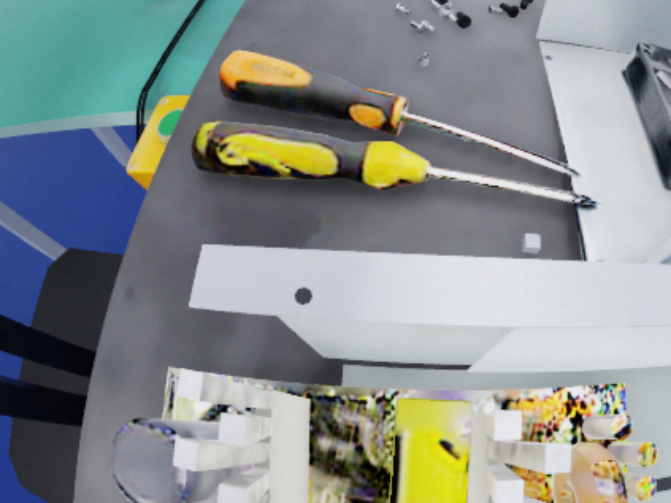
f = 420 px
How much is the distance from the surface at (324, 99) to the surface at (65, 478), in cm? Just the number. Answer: 96.8
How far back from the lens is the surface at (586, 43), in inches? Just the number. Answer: 6.8
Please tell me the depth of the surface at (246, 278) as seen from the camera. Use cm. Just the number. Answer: 5.1
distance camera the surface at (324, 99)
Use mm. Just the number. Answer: 161
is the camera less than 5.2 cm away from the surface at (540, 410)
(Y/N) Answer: N
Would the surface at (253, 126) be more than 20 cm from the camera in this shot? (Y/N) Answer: N
